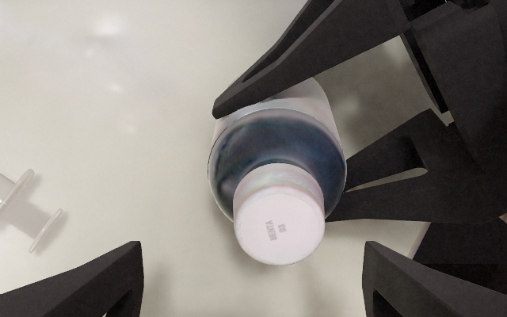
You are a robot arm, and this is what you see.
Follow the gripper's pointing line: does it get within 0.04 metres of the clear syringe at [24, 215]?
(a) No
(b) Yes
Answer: (a)
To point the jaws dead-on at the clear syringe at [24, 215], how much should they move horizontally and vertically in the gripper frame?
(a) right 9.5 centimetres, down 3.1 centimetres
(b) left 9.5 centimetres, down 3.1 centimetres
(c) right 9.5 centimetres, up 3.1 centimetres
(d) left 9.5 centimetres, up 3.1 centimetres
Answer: (b)
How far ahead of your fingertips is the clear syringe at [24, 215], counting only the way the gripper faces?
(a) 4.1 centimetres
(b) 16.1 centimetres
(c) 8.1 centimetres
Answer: (c)
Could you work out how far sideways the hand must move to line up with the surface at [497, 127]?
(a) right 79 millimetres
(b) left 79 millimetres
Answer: (a)
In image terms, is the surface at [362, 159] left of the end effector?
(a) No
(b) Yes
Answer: (a)
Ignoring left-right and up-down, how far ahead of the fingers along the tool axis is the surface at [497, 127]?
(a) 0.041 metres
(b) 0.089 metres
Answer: (a)
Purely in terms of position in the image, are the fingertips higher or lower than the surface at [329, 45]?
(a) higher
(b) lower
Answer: (b)
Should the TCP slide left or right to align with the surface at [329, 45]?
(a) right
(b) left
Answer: (a)
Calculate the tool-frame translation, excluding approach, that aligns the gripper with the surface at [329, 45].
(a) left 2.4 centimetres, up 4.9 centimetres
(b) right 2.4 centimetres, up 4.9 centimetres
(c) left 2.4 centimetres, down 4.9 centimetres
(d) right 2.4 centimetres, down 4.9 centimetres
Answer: (b)
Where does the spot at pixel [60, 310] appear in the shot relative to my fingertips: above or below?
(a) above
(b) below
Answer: (b)
